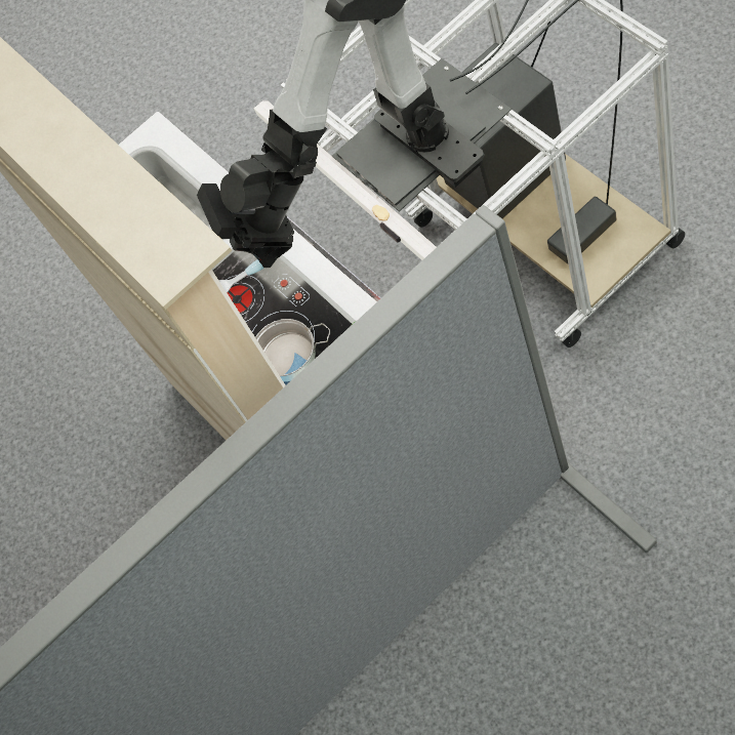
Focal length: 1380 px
[request] From where this photo was taken, how far away is pixel (681, 708)?
[reply] 2.41 m
[request] Taking 2 m as the threshold, is pixel (16, 505) beyond it from the camera?
[reply] yes
[request] Estimate how far from the lens pixel (180, 241) is.
[reply] 1.76 m
[request] how far is it pixel (732, 680) to pixel (180, 241)
[reply] 1.30 m
